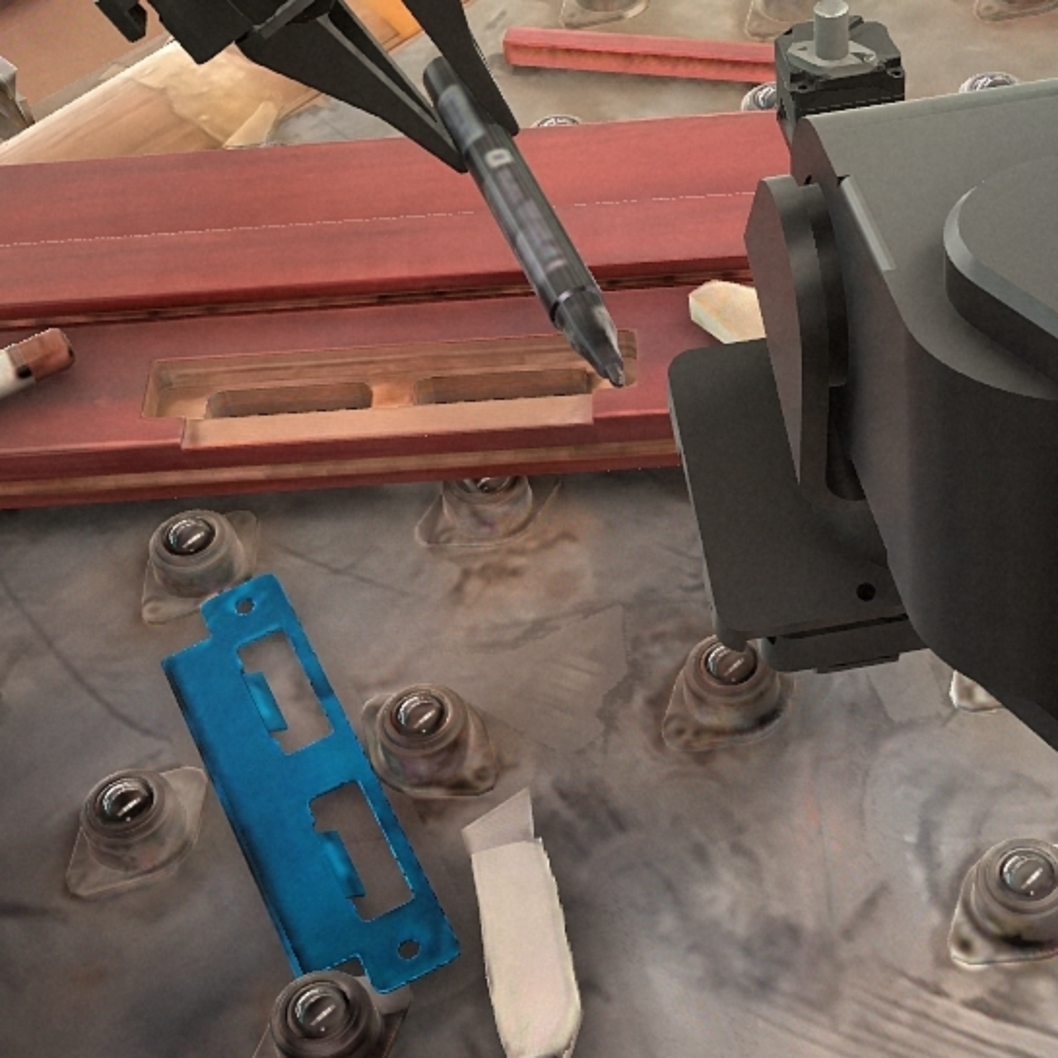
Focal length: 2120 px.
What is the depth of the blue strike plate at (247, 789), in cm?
54.4
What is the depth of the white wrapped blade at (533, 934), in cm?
52.4
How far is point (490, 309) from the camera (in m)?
0.626
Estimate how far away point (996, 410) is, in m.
0.294
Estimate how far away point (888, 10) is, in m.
0.773
